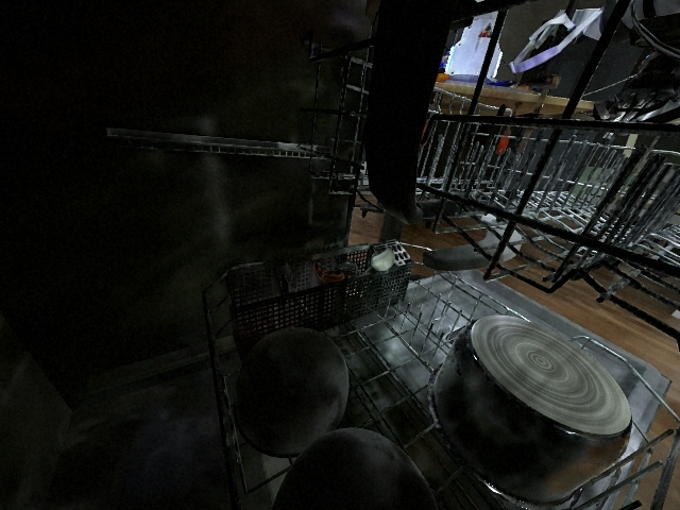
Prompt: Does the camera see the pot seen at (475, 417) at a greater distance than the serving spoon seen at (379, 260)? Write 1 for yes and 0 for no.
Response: 0

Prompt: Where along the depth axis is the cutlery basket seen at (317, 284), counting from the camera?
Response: 54 cm.

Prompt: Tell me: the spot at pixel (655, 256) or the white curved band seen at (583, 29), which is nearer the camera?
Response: The spot at pixel (655, 256).

